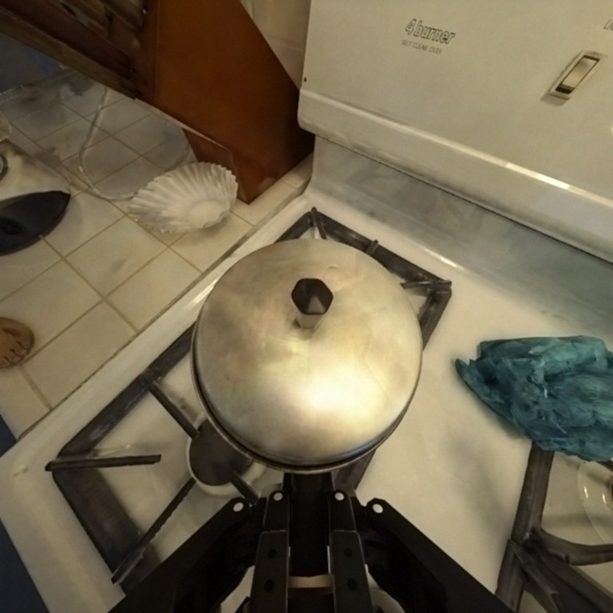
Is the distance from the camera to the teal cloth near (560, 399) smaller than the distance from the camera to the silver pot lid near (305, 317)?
No.

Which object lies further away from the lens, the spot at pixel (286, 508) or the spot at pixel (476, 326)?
spot at pixel (476, 326)

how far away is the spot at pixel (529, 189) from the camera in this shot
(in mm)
169

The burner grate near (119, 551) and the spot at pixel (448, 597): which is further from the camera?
burner grate near (119, 551)

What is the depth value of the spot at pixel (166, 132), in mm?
408

